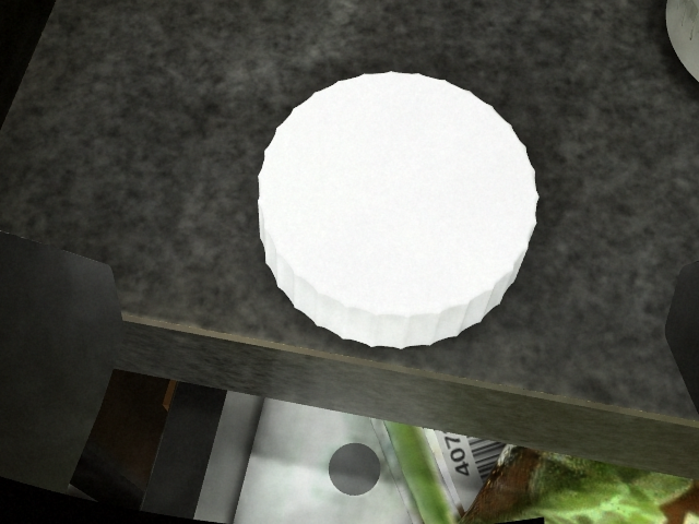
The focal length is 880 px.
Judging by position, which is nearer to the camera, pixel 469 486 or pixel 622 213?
pixel 622 213

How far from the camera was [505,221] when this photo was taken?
0.508 feet

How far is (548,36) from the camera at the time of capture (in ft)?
0.631

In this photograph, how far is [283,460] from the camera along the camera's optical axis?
0.906ft

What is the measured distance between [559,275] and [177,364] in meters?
0.082

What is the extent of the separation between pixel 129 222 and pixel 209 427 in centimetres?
7.2

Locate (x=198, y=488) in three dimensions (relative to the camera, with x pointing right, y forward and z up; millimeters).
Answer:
(-38, 219, -57)

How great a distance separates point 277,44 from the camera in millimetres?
192

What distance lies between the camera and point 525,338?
0.536 ft

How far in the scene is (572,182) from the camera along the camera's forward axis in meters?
0.177

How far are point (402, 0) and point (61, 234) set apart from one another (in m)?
0.090

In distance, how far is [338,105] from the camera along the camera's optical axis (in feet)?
0.539

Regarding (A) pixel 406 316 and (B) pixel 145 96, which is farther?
(B) pixel 145 96

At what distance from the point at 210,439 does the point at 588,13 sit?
0.451 feet

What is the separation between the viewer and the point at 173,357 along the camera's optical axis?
183mm

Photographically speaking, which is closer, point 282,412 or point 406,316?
point 406,316

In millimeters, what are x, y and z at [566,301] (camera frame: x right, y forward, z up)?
(41, 166, -8)
